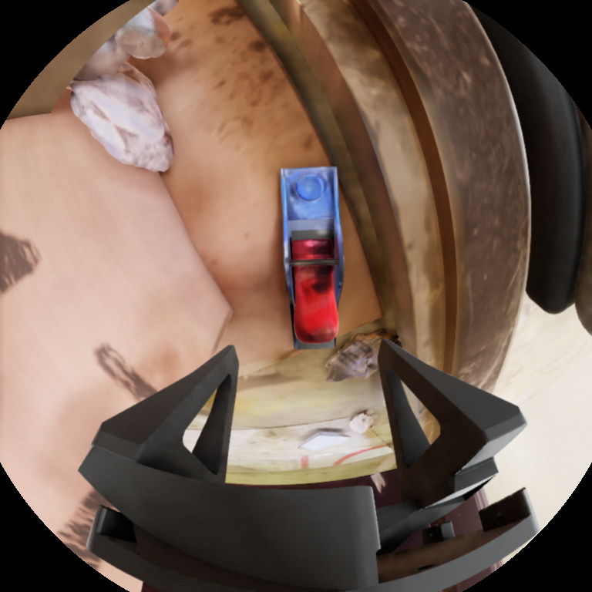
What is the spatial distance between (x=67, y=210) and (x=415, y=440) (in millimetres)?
203

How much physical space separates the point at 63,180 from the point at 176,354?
13.0cm

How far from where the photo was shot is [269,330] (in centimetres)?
24.3

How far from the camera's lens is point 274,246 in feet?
0.646

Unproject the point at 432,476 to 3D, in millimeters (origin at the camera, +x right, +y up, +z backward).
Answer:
(45, -60, -52)

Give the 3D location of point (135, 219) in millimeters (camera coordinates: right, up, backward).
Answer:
(-110, 52, -128)

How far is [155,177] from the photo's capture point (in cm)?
15.6

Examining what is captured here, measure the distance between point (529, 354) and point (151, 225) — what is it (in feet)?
2.097

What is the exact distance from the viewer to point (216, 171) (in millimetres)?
164

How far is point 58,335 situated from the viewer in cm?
6.3

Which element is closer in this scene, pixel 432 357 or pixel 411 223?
pixel 411 223

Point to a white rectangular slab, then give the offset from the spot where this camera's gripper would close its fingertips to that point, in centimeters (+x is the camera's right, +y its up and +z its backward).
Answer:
(320, 440), offset (3.7, -23.1, -25.0)

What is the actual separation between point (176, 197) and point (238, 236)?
0.221 ft

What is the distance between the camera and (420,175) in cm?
11.7

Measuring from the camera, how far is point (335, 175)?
6.23 inches

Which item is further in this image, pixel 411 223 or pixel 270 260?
pixel 270 260

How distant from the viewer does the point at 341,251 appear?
0.164 metres

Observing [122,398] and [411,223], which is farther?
[411,223]
